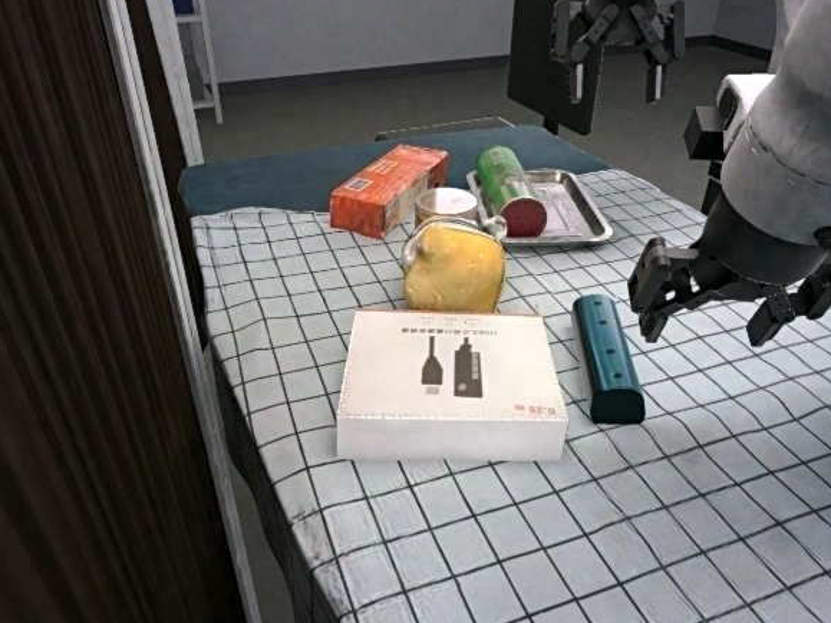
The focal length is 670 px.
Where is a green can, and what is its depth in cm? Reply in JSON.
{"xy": [494, 167], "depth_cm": 100.7}
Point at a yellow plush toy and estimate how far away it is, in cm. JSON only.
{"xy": [464, 247], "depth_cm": 70.3}
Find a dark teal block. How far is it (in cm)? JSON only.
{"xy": [603, 362], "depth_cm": 64.3}
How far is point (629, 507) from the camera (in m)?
0.551
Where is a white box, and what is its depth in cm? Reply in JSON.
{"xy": [485, 398], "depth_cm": 59.6}
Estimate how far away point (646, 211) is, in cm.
103.1
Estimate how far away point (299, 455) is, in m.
0.589
